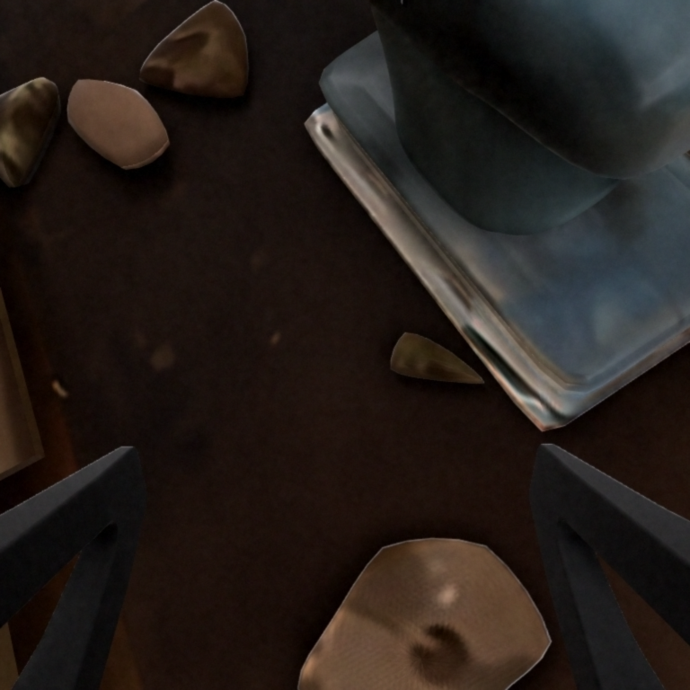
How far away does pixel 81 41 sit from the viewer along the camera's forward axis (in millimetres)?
329

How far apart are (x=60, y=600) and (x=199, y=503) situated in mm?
137

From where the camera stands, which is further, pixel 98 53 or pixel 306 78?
pixel 98 53

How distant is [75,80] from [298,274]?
0.185 m

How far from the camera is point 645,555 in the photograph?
7.5 cm

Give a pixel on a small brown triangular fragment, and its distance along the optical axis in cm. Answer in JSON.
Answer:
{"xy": [214, 45], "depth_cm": 29.2}

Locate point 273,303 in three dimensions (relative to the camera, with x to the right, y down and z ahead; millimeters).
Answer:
(-31, -18, 253)

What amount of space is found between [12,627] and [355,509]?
147 mm

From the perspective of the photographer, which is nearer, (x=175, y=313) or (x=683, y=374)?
(x=683, y=374)

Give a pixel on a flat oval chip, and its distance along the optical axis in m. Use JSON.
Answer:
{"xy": [105, 124], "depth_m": 0.279}

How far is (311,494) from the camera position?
22.4 cm

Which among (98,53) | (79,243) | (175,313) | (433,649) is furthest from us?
(98,53)

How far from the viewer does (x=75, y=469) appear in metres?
0.247

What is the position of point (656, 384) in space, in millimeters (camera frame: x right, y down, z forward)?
(114, 15, 212)

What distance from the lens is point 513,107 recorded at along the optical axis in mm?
132

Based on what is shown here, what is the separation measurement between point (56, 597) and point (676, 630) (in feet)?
0.770

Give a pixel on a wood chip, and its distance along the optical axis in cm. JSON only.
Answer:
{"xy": [432, 358], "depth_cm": 22.2}

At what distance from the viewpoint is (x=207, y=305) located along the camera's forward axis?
26.0cm

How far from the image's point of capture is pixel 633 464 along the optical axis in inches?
8.07

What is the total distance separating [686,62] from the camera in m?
0.109
